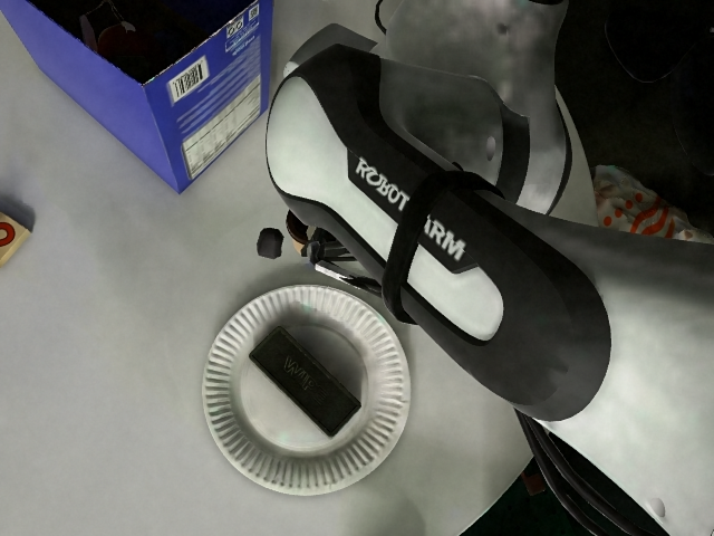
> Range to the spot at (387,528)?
734mm
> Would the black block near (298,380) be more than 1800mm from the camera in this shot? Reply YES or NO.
NO
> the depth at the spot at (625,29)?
2205mm
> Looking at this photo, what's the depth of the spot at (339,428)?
723mm
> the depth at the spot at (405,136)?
321mm
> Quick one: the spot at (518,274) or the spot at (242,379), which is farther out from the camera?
the spot at (242,379)
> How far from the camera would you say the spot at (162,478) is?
727mm
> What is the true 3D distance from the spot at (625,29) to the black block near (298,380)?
1937mm
